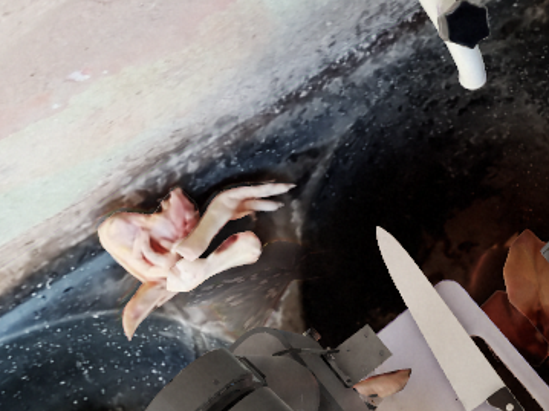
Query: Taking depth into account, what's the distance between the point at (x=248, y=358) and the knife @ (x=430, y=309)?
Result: 371mm
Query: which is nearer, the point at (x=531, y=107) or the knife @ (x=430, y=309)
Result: The knife @ (x=430, y=309)
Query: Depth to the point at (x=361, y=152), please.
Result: 881mm
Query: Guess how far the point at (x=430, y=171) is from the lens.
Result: 943mm
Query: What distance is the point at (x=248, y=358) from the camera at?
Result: 450mm
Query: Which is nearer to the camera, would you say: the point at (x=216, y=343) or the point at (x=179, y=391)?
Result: The point at (x=179, y=391)
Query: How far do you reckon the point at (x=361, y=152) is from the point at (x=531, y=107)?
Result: 188mm
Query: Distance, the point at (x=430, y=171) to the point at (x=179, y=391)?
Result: 606mm
